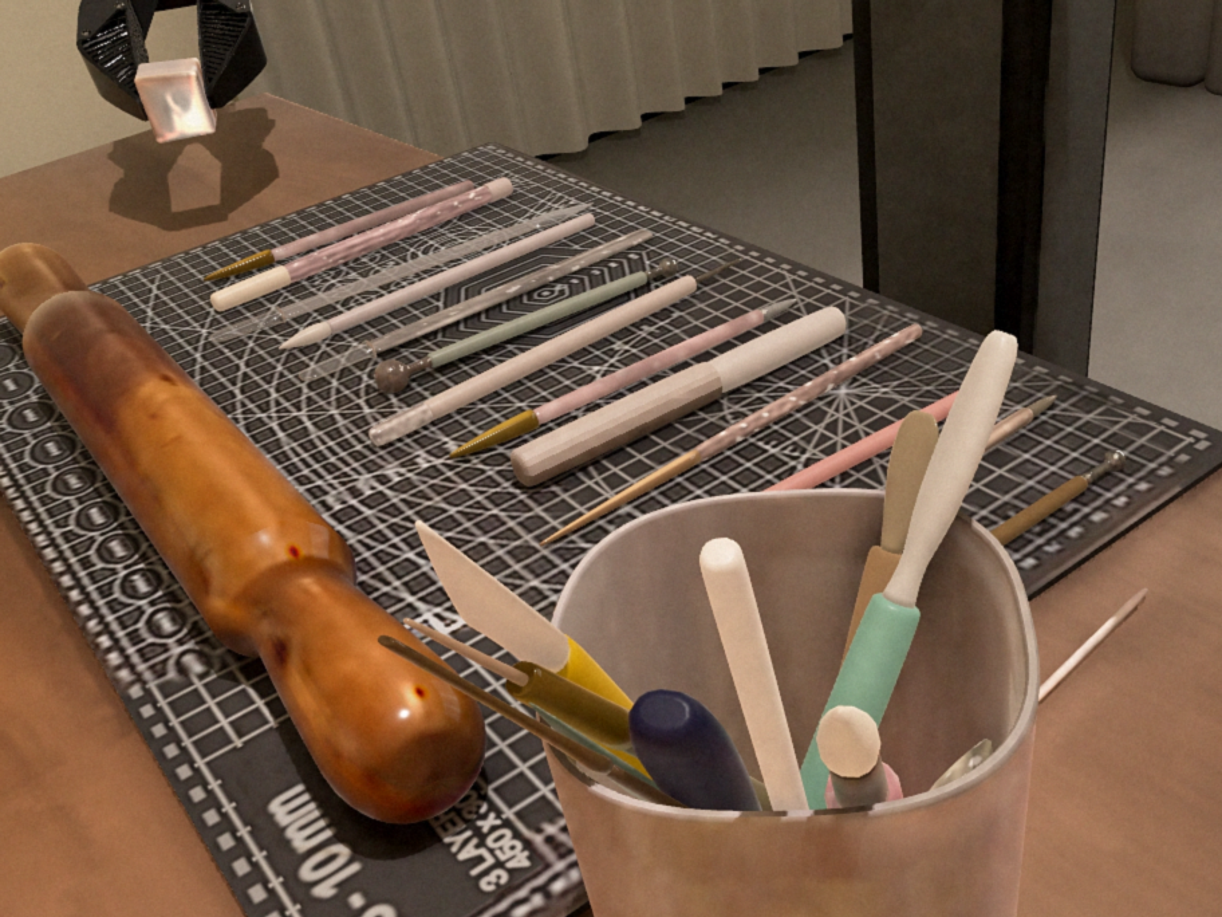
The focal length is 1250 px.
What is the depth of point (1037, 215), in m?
0.819
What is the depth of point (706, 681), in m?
0.242
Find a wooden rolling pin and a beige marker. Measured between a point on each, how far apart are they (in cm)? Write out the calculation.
Wooden rolling pin: at (315, 622), depth ~ 30.0 cm
Beige marker: at (688, 385), depth ~ 42.1 cm
Difference in the image plane ~ 11.3 cm
Depth difference = 42.1 - 30.0 = 12.1 cm
Straight-line distance = sqrt(difference in the image plane**2 + depth difference**2) = sqrt(11.3**2 + 12.1**2) = 16.6 cm
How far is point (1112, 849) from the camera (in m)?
0.267
